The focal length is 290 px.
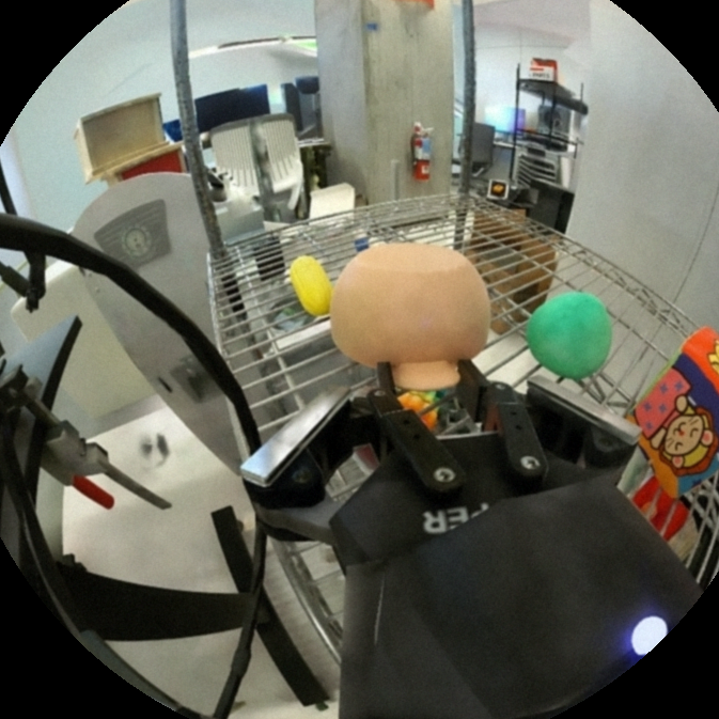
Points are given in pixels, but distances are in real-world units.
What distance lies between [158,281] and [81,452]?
33.6 cm

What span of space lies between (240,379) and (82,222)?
46.8 cm

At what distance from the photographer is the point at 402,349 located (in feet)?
0.52

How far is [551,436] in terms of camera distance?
109mm

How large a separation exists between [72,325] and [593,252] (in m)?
0.75

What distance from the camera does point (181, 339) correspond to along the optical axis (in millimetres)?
487

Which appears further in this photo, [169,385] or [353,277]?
[169,385]

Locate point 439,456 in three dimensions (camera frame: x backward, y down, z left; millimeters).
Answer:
(-75, 27, -22)

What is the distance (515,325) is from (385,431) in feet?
0.74

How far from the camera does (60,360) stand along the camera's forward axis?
18.7 centimetres

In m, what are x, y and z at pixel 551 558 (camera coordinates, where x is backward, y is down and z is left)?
(-0.025, 0.026, -0.024)

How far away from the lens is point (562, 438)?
0.319ft

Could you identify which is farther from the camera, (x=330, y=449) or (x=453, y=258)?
(x=453, y=258)

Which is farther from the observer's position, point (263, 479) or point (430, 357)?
point (430, 357)

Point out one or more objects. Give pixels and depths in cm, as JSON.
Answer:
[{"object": "green ball", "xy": [579, 346], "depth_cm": 15.2}, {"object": "yellow toy corn", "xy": [317, 292], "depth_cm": 22.8}, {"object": "cube", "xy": [687, 393], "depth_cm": 8.6}, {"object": "wooden chest", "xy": [134, 139], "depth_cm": 31.3}, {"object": "bowl", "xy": [376, 291], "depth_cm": 15.9}]

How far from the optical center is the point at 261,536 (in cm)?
10.0

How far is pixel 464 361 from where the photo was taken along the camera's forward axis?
0.16m

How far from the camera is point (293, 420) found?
96mm
